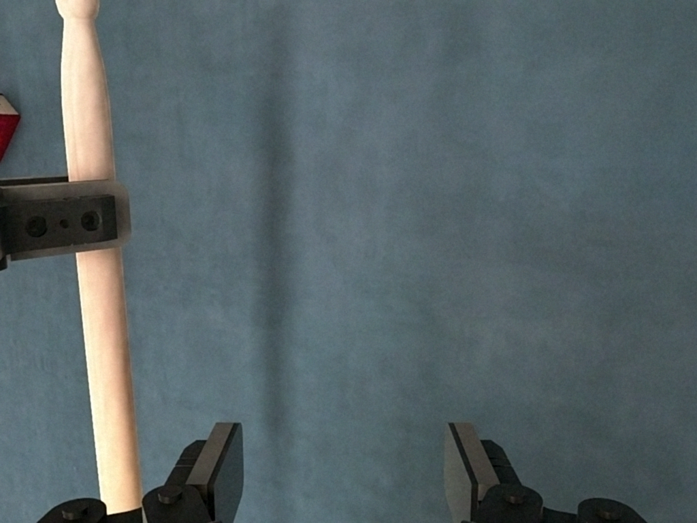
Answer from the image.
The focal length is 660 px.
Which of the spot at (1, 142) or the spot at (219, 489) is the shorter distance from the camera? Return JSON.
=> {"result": "spot at (219, 489)"}
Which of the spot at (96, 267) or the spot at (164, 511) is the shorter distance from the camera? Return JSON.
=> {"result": "spot at (164, 511)"}
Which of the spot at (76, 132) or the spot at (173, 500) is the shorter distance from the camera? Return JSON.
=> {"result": "spot at (173, 500)"}
